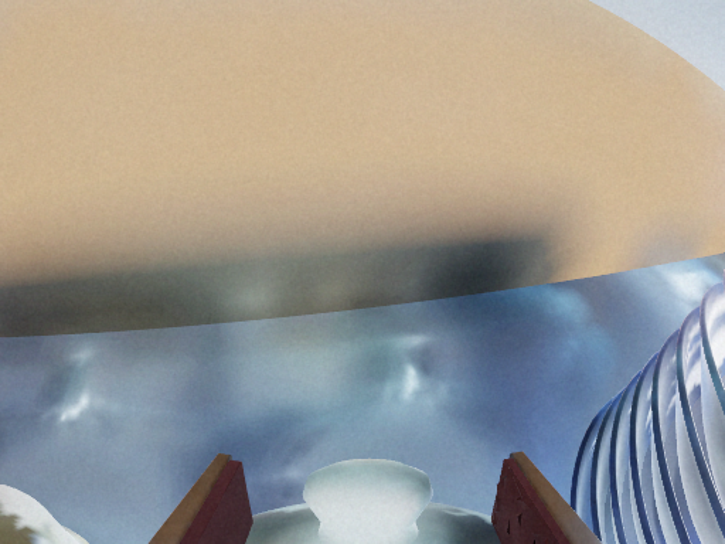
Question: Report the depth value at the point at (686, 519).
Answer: 8.4 cm

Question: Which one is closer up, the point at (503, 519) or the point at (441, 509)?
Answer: the point at (503, 519)

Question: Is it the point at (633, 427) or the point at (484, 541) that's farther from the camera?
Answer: the point at (633, 427)

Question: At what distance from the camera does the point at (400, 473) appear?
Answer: 8.6 cm

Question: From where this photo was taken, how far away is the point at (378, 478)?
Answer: 8.3 cm

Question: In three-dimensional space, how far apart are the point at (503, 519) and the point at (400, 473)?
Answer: 3.1 cm

